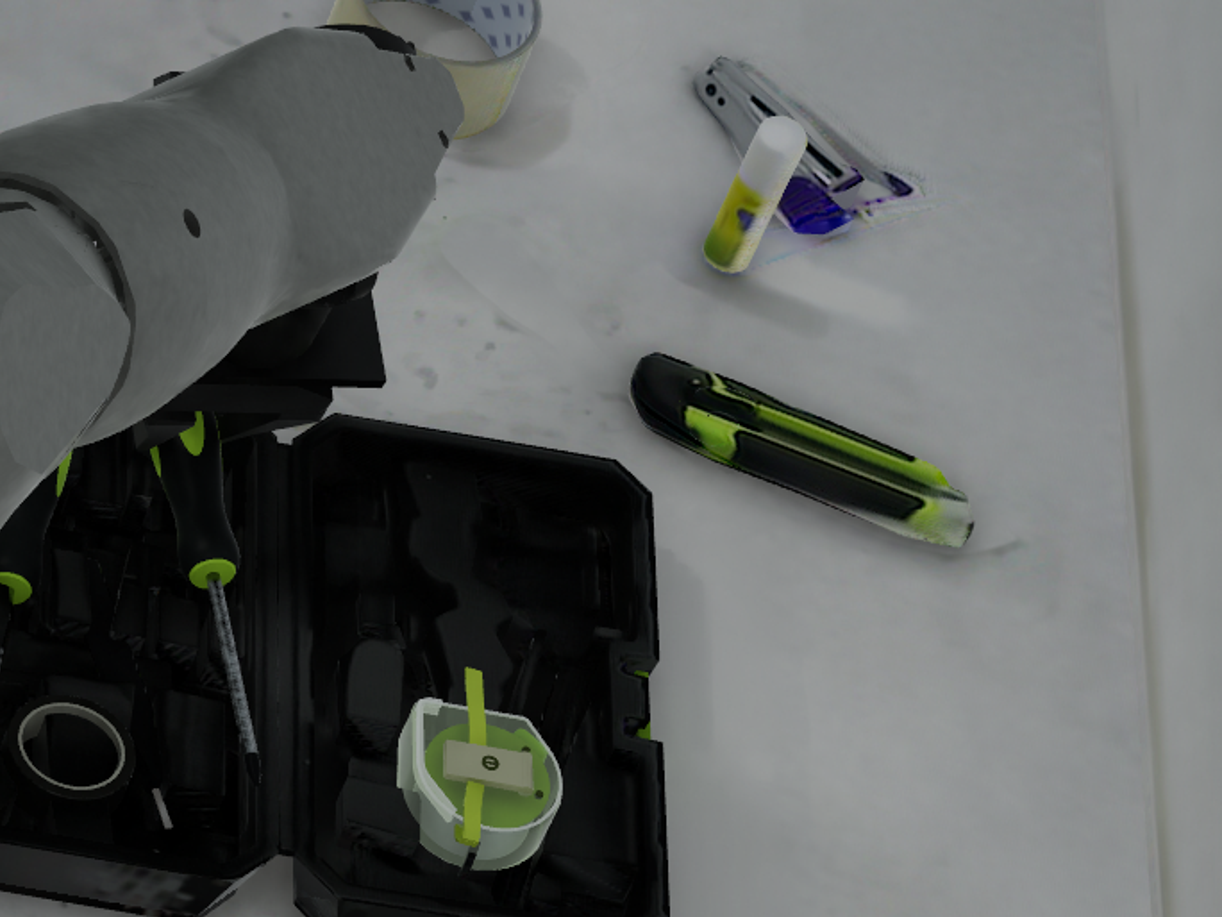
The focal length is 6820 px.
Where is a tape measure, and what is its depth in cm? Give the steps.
Pixel: (477, 753)
Edges: (419, 700), (527, 857)
Size in the image = √((527 - 419)² + (857 - 700)²) = 191 px
True size ≈ 7.4 cm
Depth = focal length · true size / size in the image = 6820 · 7.4 / 191 = 264.2 cm
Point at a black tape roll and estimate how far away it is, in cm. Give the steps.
Pixel: (29, 799)
Edges: (3, 761), (135, 750)
Size in the image = √((135 - 3)² + (761 - 750)²) = 132 px
True size ≈ 5.2 cm
Depth = focal length · true size / size in the image = 6820 · 5.2 / 132 = 268.7 cm
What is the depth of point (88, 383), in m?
2.133
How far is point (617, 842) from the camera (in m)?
2.663
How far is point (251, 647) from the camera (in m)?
2.678
